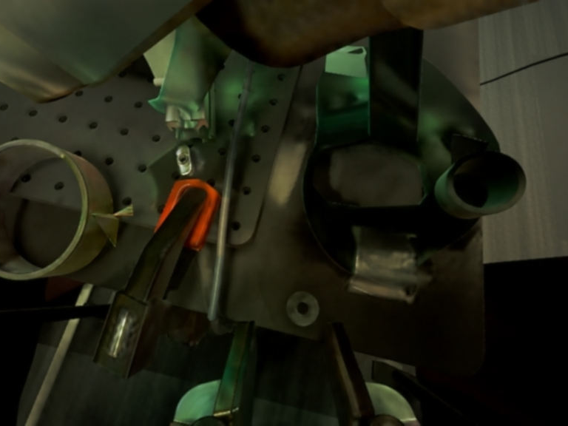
Input: Find the depth of the washer at x=308, y=319. Tell me briefly.
Output: 14.6cm or so.
Input: Need depth of the spot at pixel x=240, y=252 from the camera. Tell me briefly.
Output: Around 16.3cm.
Input: Could you work out the distance between the spot at pixel x=240, y=252 and the washer at x=308, y=319? Answer in a sentence.
Output: The distance is about 6.0cm.
Input: The spot at pixel x=222, y=264 — depth? Tell me briefly.
Output: Estimated at 13.9cm.
Input: Please compare the spot at pixel x=220, y=341 and the spot at pixel x=563, y=163 and say which is nearer to the camera. Answer in a sentence.
Output: The spot at pixel x=220, y=341 is closer.
Input: Could you work out the distance between the spot at pixel x=529, y=166 and the spot at pixel x=222, y=264? Answer in a sentence.
Output: That's roughly 154.9cm.
Input: Tell me how far into the scene the spot at pixel x=15, y=394 sits, measured from the camera. Tell me briefly.
Output: 78.3cm or so.
Input: What is the depth value of the spot at pixel x=529, y=166? Answer in a sentence.
Output: The spot at pixel x=529, y=166 sits about 111.6cm away.
